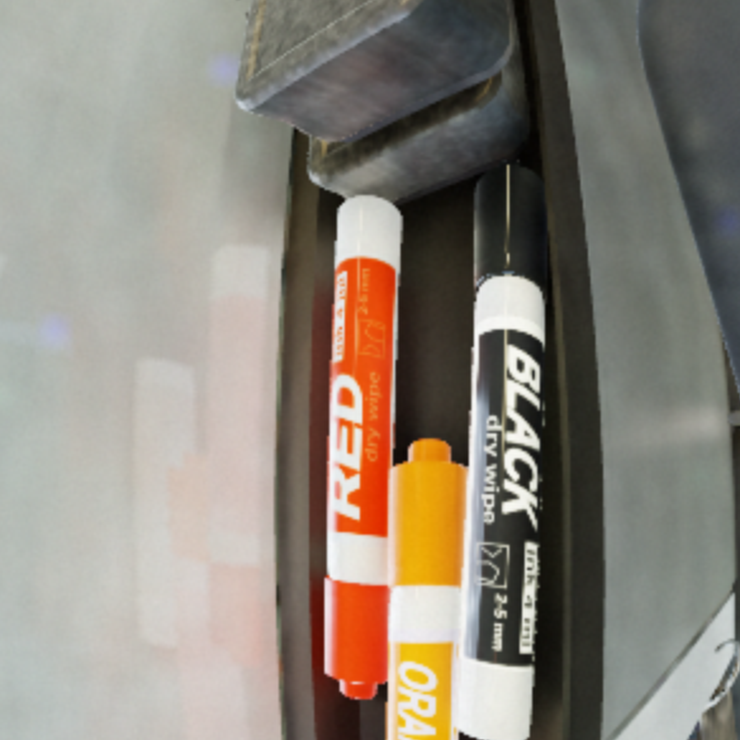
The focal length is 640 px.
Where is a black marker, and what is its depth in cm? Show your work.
Position in the image: (513, 497)
Opposite edges: (466, 507), (539, 511)
Span in pixels = √((539 − 466)² + (511 − 507)²) = 73 px
True span ≈ 1.4 cm
Depth = focal length × true span / span in pixels = 640 × 1.4 / 73 = 12.3 cm
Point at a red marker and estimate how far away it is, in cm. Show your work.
Position in the image: (358, 533)
Opposite edges: (355, 582), (369, 195)
Span in pixels = √((369 − 355)² + (582 − 195)²) = 387 px
True span ≈ 9.2 cm
Depth = focal length × true span / span in pixels = 640 × 9.2 / 387 = 15.2 cm
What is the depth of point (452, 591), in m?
0.129
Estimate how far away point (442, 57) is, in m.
0.107
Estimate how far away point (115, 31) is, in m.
0.124
